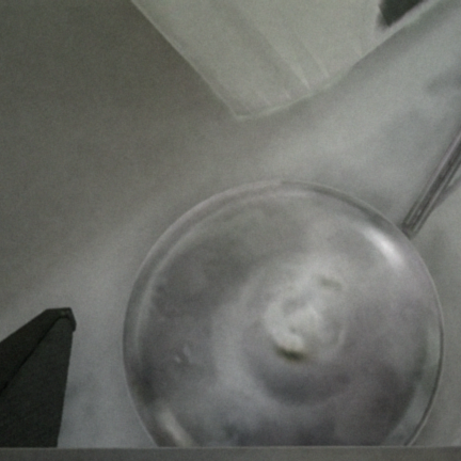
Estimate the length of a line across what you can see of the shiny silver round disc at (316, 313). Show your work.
True size ≈ 6.5 cm
Edge pixels: (123, 313), (442, 313)
Apparent size = 442 - 123 = 319 px
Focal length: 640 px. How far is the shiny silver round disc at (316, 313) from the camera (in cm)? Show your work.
Distance = focal length × true size / apparent size = 640 × 6.5 / 319 = 13.0 cm
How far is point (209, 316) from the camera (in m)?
0.13
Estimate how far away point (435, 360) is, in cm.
13.0
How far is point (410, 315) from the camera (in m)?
0.13
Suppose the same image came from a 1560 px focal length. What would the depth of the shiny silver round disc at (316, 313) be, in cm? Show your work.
Distance = focal length × true size / apparent size = 1560 × 6.5 / 319 = 31.8 cm
